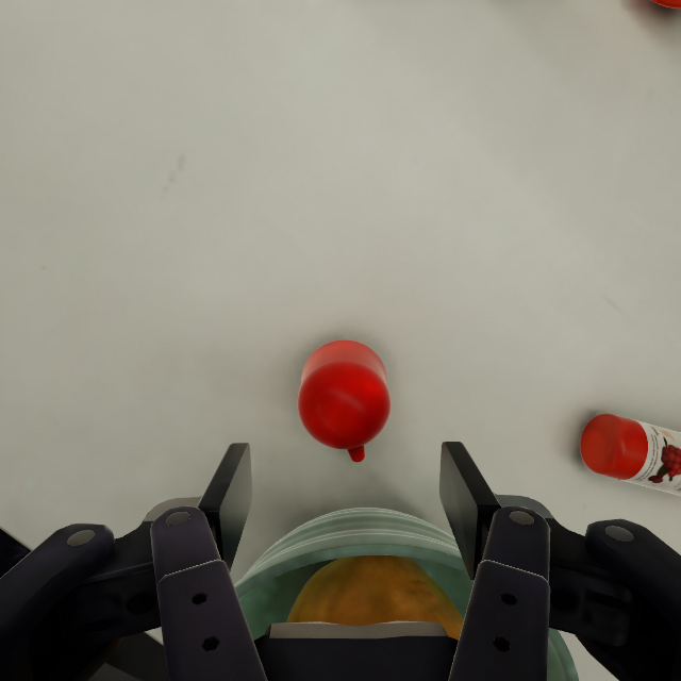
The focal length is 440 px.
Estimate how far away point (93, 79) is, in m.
0.204
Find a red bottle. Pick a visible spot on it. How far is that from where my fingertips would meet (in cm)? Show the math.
Where the fingertips would meet: pixel (347, 466), depth ≈ 14.9 cm
Red bottle: pixel (653, 458), depth ≈ 21.1 cm
Forward = object depth - fingertip depth = 21.1 - 14.9 = 6.2 cm
Right of the fingertips ≈ 14.9 cm
Down from the fingertips ≈ 1.4 cm
Straight-line distance = sqrt(forward^2 + right^2 + down^2) = sqrt(6.2^2 + 14.9^2 + 1.4^2) = 16.2 cm
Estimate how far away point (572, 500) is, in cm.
25.0
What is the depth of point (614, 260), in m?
0.222
